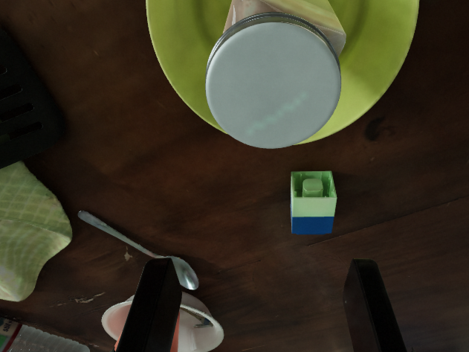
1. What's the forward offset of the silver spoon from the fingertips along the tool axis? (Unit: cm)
14.7
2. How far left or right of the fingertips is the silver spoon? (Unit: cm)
left: 8.2
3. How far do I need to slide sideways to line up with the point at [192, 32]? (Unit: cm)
left: 3.9
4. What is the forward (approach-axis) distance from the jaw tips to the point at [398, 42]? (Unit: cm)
10.3
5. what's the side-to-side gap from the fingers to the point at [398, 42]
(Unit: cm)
right: 6.5
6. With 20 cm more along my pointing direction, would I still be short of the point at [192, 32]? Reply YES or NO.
NO.
